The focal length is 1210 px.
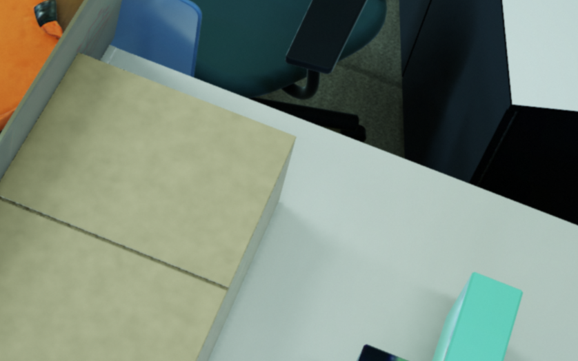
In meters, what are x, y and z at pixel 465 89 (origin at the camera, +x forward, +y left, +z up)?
(2.132, -0.310, 0.159)

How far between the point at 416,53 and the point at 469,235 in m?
0.853

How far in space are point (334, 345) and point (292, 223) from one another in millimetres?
197

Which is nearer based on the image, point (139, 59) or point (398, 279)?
point (398, 279)

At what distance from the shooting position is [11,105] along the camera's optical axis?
1.661 m

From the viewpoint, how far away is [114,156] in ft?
5.184

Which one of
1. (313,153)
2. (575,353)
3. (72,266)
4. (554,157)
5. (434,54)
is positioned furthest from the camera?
(434,54)

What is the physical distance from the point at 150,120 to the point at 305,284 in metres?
0.321

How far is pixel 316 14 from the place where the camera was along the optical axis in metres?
1.899

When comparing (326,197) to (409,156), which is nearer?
(326,197)

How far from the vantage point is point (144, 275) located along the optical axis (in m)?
1.495

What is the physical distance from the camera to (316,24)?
6.193 feet

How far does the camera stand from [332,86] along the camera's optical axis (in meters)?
2.721

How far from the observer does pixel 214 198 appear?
1.568 meters

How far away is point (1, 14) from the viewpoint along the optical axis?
5.709 ft

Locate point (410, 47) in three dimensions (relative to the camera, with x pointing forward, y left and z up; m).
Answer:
(2.644, -0.265, 0.289)

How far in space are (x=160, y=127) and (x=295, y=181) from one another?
27.0cm
